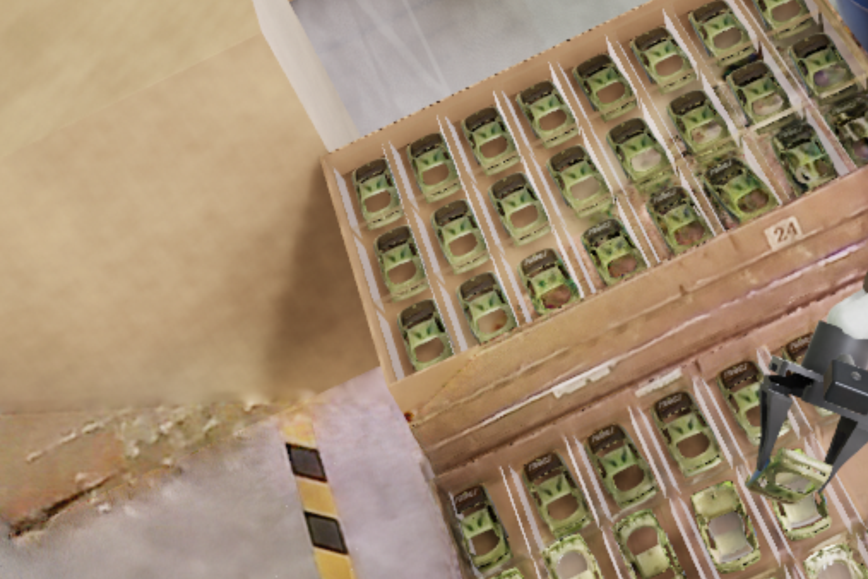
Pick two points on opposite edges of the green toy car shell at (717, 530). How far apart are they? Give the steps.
Real size ≈ 5.4 cm
Opposite edges: (701, 536), (749, 520)
Size in the image = sqrt((749 - 701)^2 + (536 - 520)^2) = 51 px
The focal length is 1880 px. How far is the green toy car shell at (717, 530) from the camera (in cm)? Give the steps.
Depth = focal length * real size / size in the image = 1880 * 5.4 / 51 = 199.1 cm
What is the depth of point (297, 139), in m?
2.39
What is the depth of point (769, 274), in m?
2.10
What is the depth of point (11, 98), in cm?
238.3
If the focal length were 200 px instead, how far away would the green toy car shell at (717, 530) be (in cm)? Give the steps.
Depth = focal length * real size / size in the image = 200 * 5.4 / 51 = 21.2 cm
